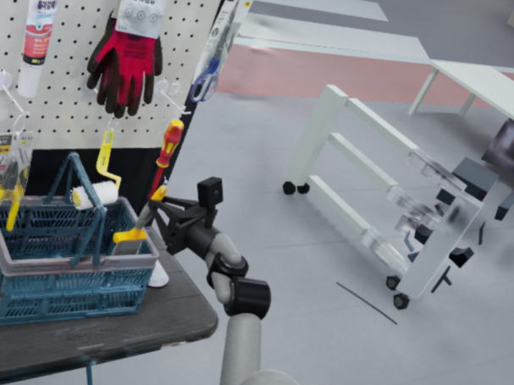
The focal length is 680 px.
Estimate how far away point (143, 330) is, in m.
1.348
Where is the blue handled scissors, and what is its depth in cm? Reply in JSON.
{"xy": [223, 43], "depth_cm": 118.2}
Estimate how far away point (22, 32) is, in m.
1.083
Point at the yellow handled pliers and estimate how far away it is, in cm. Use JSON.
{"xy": [8, 150], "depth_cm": 111.8}
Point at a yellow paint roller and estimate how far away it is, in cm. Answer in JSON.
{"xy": [107, 192], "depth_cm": 125.8}
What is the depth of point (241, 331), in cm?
103.1
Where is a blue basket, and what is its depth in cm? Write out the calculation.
Position in the image: (40, 271)
Opposite edges: (58, 170), (71, 319)
Size in pixels = sqrt((71 - 58)**2 + (319 - 170)**2) = 150 px
True size ~ 28.9 cm
Depth = focal length * true size / size in pixels = 680 * 28.9 / 150 = 131.0 cm
